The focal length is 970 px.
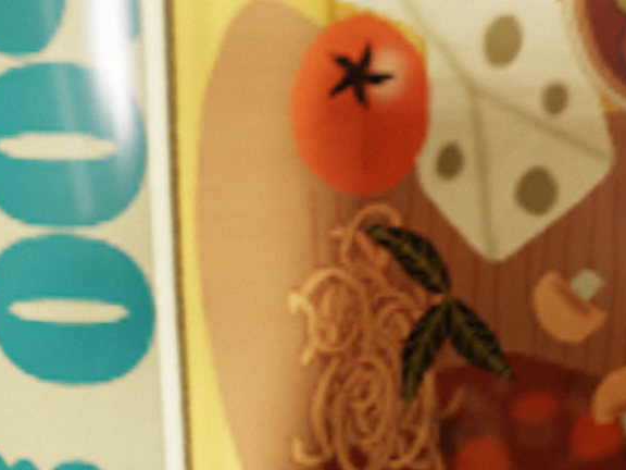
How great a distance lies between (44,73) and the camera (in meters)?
0.064

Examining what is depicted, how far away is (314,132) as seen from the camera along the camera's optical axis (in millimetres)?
66

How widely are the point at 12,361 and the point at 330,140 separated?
0.028 m

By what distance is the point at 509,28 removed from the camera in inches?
2.57

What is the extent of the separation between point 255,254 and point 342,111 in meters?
0.012

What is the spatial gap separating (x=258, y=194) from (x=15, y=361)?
2.2 centimetres

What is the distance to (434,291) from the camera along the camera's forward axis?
7.0 cm

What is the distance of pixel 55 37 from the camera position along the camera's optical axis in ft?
0.208

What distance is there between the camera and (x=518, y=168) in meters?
0.068

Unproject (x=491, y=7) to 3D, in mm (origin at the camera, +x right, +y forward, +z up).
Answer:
(12, 65, 15)

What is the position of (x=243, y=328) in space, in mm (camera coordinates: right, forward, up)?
(-5, 69, -7)

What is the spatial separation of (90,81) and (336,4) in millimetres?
17

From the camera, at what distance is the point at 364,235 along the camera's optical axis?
0.068 metres

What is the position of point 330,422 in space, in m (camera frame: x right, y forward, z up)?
(0.001, 0.071, -0.014)

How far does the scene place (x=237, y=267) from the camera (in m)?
0.067

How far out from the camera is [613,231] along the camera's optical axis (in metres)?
0.070

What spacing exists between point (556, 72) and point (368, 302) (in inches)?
0.82
